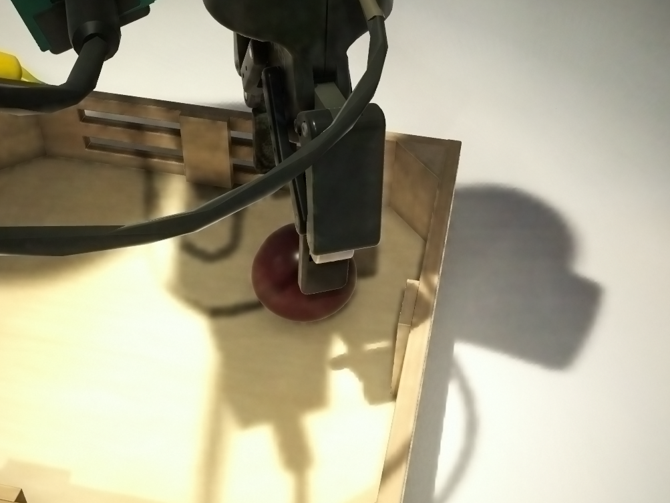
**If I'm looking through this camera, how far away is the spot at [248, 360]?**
42.5 cm.

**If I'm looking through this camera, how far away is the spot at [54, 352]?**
42.5 cm.

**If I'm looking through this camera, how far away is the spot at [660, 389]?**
42.5 cm.

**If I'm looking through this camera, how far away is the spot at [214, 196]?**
52.3 cm.

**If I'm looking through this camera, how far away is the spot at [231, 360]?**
42.5 cm.

